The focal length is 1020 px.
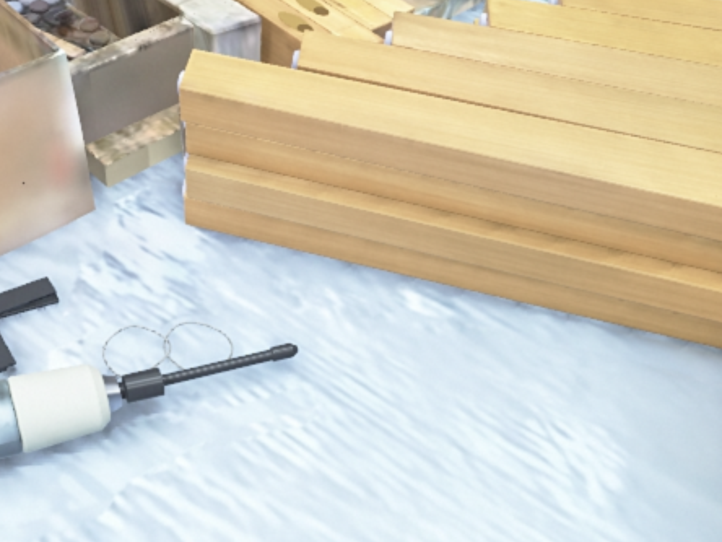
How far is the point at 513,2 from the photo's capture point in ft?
2.501

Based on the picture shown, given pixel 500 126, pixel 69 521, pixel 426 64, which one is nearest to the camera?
pixel 69 521

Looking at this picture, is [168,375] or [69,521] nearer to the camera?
[69,521]

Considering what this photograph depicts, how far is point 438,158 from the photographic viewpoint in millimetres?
636

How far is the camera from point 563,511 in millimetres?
572

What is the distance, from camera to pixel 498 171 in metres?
0.632

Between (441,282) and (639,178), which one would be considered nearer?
(639,178)

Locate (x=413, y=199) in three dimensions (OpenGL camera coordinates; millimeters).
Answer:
(34, 46, -665)

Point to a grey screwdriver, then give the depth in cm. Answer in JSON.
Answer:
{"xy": [30, 420], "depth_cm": 54.0}

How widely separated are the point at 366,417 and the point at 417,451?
37 mm

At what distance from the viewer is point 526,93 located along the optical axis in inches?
26.67

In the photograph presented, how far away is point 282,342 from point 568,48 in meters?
0.290

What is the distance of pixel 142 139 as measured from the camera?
742mm

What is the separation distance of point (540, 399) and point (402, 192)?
15.8 cm

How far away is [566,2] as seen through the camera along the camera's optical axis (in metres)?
0.769

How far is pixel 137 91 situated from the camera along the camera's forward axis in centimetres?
74.0

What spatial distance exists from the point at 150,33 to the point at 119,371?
0.260 meters

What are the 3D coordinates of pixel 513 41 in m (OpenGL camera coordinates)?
(0.106, 0.160, -0.723)
